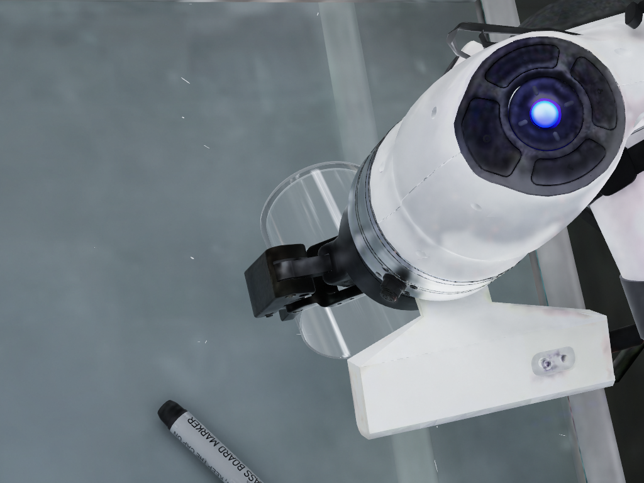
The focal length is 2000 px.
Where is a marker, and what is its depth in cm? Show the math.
Position in the image: (193, 436)
Edges: (199, 458), (217, 439)
Span in pixels = sqrt((217 - 199)**2 + (458 - 439)**2) = 26 px
Real span ~ 1.5 cm
Distance = focal length * real span / span in pixels = 2000 * 1.5 / 26 = 115.4 cm
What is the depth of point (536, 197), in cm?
83.4
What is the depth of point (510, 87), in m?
0.836
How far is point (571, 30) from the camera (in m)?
0.893
